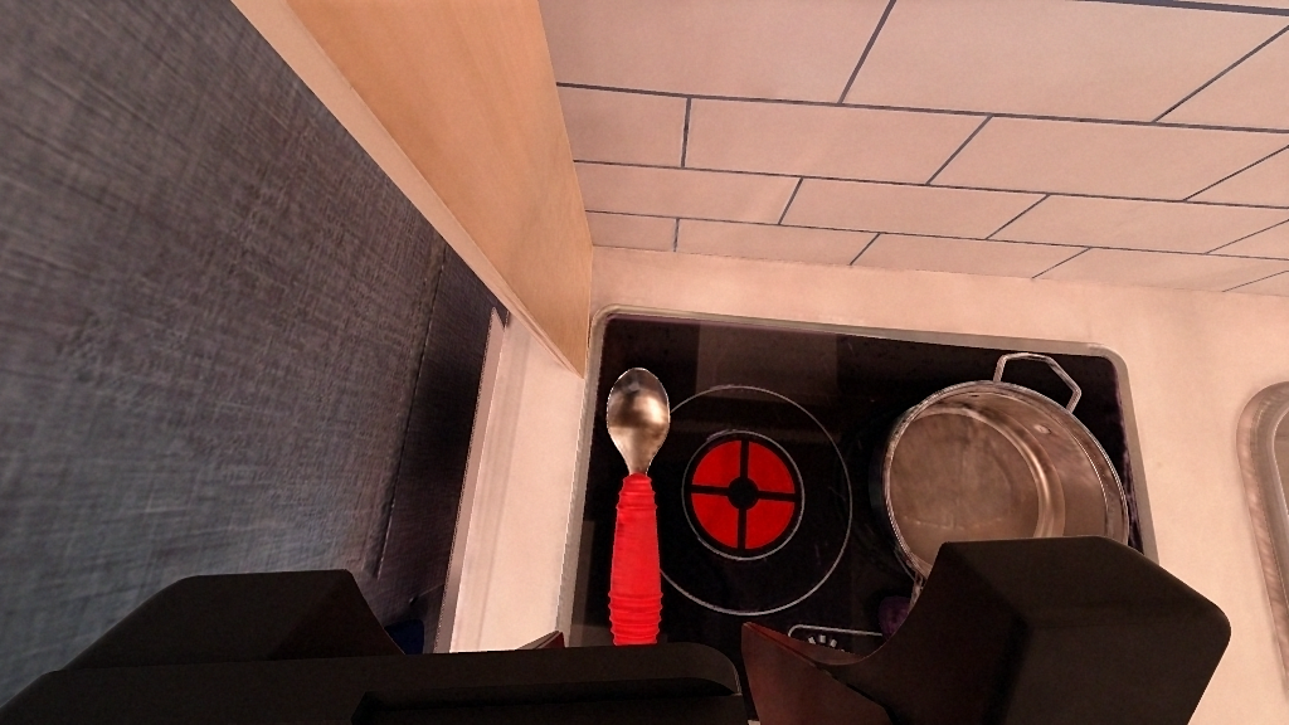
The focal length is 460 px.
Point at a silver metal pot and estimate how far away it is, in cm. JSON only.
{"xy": [972, 472], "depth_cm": 22.4}
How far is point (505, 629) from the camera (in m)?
0.22
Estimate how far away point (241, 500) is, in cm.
18.8
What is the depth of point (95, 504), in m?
0.14
